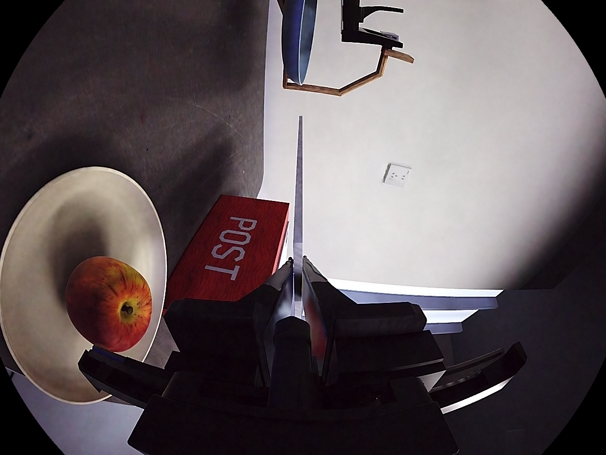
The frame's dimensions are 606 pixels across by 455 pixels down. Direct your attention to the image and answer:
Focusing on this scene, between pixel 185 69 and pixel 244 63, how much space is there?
237mm

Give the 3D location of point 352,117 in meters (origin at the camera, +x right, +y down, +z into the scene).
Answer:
(0.156, -0.343, 0.642)

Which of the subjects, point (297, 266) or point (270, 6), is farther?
point (270, 6)

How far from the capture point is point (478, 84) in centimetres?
46.6

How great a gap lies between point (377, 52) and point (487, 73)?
14.93 inches

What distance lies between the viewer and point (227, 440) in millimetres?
23

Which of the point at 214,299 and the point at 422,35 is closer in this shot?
the point at 214,299

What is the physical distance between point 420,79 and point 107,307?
79.6 cm

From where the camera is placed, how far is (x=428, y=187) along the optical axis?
2.566 feet

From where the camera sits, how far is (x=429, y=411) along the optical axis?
1.05 inches

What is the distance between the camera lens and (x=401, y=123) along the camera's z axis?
0.63 meters

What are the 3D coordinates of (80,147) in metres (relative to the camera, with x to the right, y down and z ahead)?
(-0.170, -0.061, 0.105)

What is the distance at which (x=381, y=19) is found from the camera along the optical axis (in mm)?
406

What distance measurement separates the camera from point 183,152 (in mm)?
269

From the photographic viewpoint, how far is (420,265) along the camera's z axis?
1129 mm

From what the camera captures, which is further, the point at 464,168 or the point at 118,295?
the point at 464,168

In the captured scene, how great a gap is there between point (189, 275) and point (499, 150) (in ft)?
3.38
